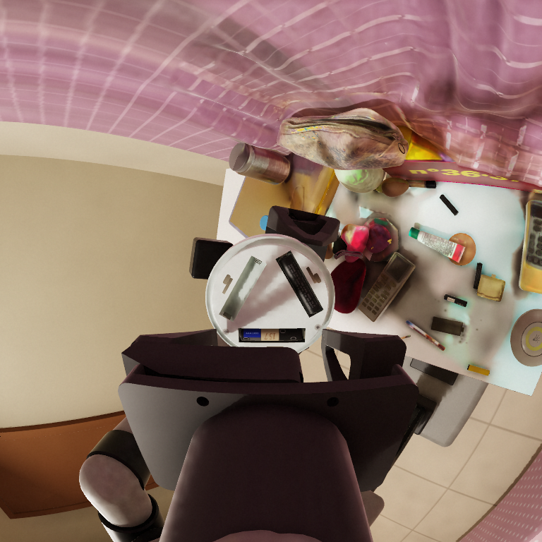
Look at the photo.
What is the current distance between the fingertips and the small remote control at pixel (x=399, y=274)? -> Distance from the claw tips to the small remote control at pixel (x=399, y=274) is estimated at 35.5cm.
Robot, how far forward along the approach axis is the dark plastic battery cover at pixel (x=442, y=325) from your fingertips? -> Measured along the approach axis, the fingertips are short of the dark plastic battery cover at pixel (x=442, y=325) by 20.4cm.
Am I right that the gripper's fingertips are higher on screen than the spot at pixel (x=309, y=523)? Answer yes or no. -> Yes.
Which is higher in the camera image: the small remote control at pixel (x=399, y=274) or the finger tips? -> The small remote control at pixel (x=399, y=274) is higher in the camera image.
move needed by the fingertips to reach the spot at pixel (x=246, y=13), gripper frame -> To touch the spot at pixel (x=246, y=13), the robot must shift its gripper 1.9cm left, 26.3cm up and 2.8cm forward.
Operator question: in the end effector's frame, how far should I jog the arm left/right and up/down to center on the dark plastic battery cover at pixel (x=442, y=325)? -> In the tool frame, pointing the fingers straight at the dark plastic battery cover at pixel (x=442, y=325) calls for a shift of 30.2cm right and 9.6cm down.
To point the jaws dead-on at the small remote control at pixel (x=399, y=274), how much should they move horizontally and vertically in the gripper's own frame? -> To center the small remote control at pixel (x=399, y=274) on the tool axis, the gripper moves 23.3cm right and 1.8cm down.
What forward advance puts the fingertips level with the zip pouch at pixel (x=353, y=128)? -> Projected onto the approach axis, the distance from the fingertips to the zip pouch at pixel (x=353, y=128) comes to 16.3cm.
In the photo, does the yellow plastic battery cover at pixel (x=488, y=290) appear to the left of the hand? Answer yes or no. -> no
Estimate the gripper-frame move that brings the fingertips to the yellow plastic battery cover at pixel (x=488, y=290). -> The fingertips will meet the yellow plastic battery cover at pixel (x=488, y=290) after a gripper-frame move of 35.8cm right, 2.0cm down and 15.8cm forward.
